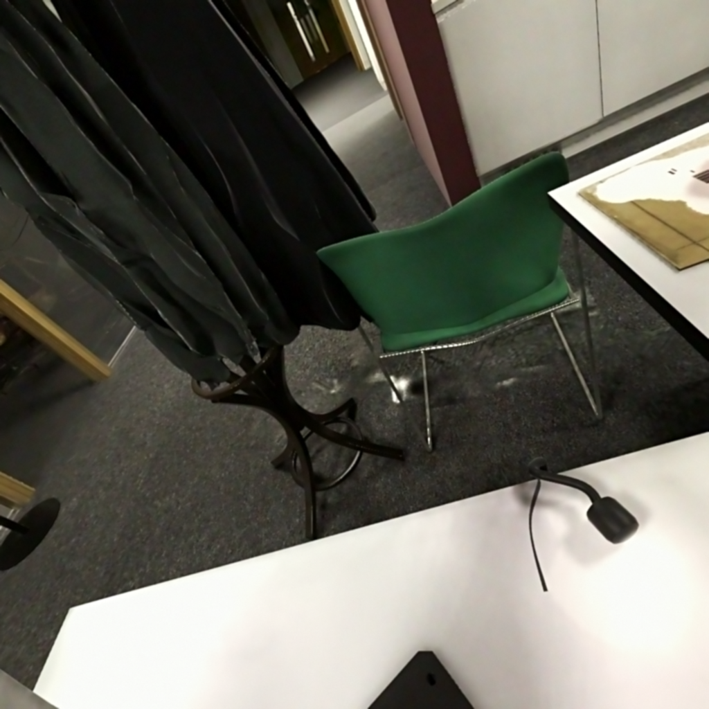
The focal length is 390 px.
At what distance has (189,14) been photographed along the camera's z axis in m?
0.613

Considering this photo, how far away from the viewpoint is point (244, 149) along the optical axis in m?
0.711

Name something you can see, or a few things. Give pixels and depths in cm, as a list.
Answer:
- coat stand (264, 392): 111.1 cm
- green chair (413, 291): 78.6 cm
- black jacket (205, 279): 62.9 cm

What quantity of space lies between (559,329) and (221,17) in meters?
1.216

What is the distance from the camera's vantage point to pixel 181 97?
24.45 inches

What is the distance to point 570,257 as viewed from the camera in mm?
1539

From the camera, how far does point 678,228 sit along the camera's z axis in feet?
1.330

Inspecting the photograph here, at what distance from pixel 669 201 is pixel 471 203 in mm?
259

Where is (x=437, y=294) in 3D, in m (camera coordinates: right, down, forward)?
(0.167, -0.121, 0.790)

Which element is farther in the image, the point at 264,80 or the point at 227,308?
the point at 264,80

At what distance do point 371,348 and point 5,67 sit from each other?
2.458 ft

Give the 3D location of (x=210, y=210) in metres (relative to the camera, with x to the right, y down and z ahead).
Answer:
(-0.251, -0.249, 0.682)

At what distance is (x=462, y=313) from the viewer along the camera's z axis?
0.840 m

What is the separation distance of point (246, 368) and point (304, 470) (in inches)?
15.15

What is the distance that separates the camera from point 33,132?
50.4 centimetres

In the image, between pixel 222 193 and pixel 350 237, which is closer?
pixel 222 193

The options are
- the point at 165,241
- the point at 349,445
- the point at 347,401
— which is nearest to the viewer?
the point at 165,241

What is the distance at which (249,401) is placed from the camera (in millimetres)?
1039
